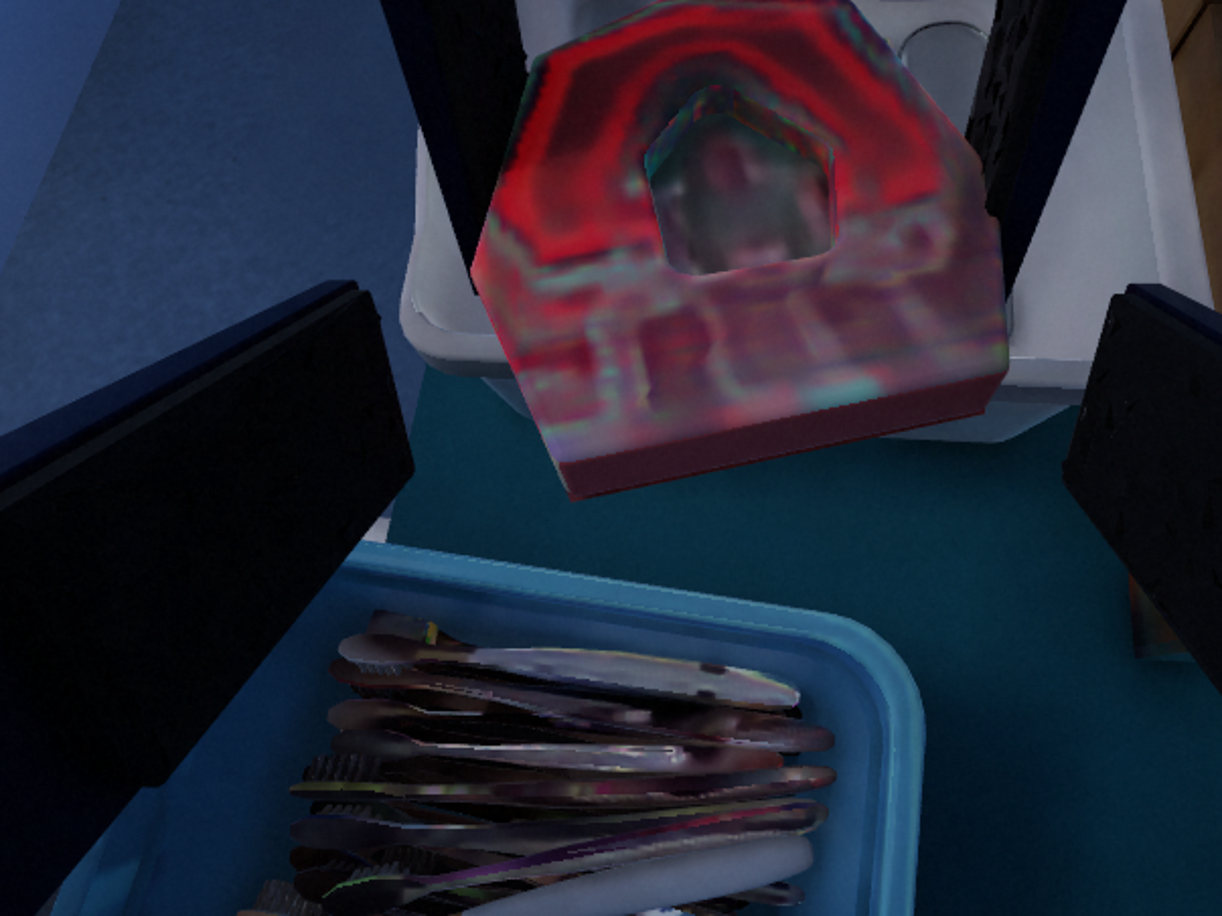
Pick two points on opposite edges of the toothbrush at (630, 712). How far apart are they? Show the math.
Physical span ≈ 18.5 cm
Opposite edges: (328, 671), (834, 740)
Span in the image = √((834 - 328)² + (740 - 671)²) = 511 px
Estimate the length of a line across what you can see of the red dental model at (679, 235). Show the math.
Physical span ≈ 7.1 cm
Opposite edges: (472, 280), (982, 171)
Span in the image = √((982 - 472)² + (280 - 171)²) = 522 px
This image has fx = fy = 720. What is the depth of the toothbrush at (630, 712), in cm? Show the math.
Distance from the camera = focal length · physical span / span in the image = 720 · 18.5 / 511 = 26.1 cm
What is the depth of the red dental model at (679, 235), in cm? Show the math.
Distance from the camera = focal length · physical span / span in the image = 720 · 7.1 / 522 = 9.8 cm
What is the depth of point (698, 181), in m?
0.11
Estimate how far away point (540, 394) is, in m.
0.09
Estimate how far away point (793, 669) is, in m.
0.24
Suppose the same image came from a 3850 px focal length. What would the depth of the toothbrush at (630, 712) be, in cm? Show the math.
Distance from the camera = focal length · physical span / span in the image = 3850 · 18.5 / 511 = 139.4 cm
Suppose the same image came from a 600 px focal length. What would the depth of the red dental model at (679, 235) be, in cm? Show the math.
Distance from the camera = focal length · physical span / span in the image = 600 · 7.1 / 522 = 8.2 cm
